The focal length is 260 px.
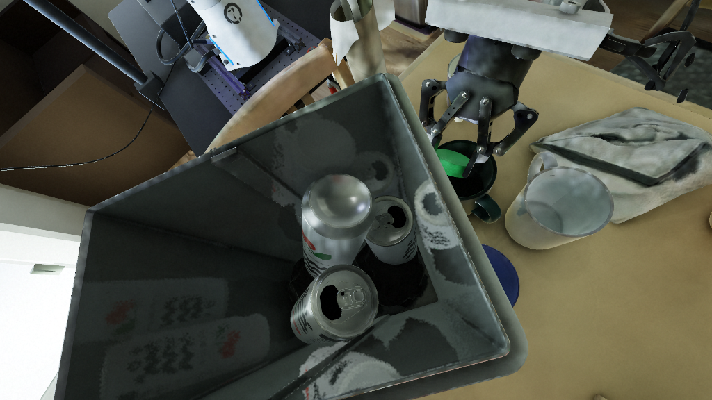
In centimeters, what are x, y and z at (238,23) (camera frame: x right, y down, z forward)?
(-26.9, -40.4, 58.9)

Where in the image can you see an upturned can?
(329,222)

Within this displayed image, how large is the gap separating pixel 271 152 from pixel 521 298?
41.2 centimetres

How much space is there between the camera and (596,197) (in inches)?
12.42

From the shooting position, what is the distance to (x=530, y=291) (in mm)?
385

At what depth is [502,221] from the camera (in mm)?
427

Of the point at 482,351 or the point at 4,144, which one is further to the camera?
the point at 4,144

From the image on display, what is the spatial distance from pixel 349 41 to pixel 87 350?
324 millimetres

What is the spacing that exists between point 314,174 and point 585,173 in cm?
32.7

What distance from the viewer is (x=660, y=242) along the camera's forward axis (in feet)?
1.189

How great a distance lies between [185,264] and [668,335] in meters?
0.570

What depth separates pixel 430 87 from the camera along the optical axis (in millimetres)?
329

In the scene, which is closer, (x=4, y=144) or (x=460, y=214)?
(x=460, y=214)

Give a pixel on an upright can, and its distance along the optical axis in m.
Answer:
(395, 230), 0.252 m

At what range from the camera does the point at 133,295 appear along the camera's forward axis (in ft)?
0.584

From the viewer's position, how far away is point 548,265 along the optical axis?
38.9 centimetres

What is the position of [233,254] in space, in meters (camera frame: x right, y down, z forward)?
(-0.135, 0.060, 0.285)

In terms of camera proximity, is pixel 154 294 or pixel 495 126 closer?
pixel 154 294

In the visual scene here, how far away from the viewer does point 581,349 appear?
1.140 feet

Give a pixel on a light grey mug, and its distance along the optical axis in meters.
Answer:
(571, 208), 0.368 meters
